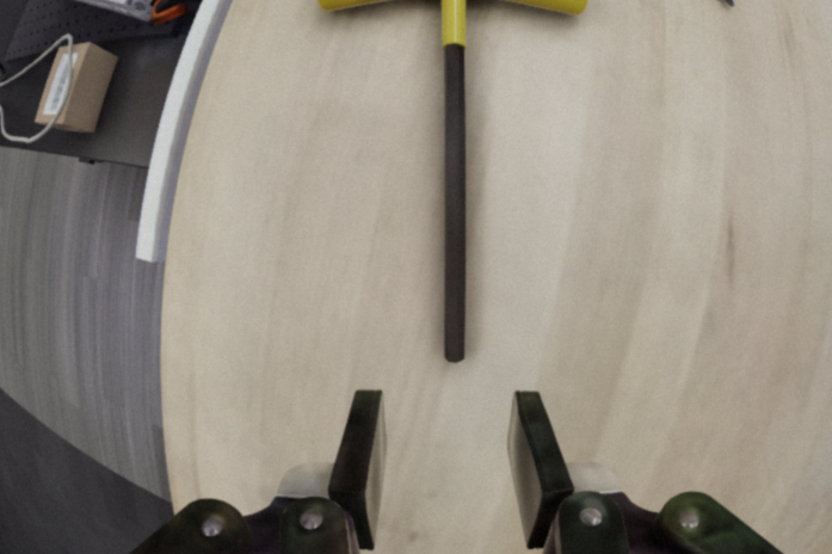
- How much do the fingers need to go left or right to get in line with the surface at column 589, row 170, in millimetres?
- Right by 66 mm
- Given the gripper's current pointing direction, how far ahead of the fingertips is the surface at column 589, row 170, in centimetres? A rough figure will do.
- 8 cm
